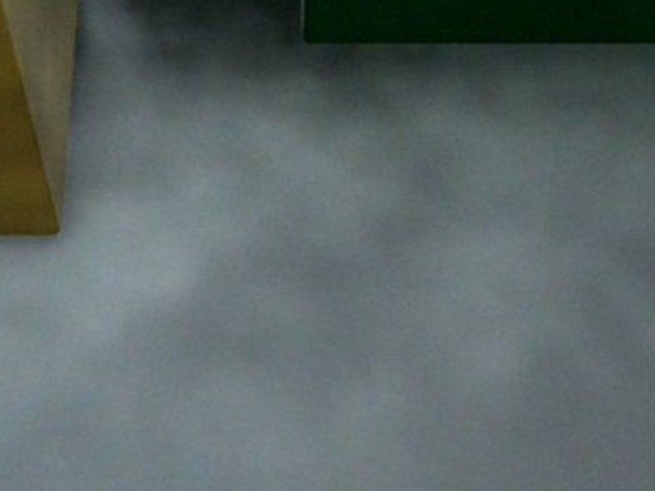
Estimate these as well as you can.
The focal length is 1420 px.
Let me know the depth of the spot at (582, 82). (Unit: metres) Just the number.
1.251
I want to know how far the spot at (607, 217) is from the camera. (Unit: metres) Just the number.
1.189
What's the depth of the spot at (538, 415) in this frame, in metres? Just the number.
1.104
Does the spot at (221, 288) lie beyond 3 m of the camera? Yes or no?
no
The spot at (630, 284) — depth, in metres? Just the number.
1.160
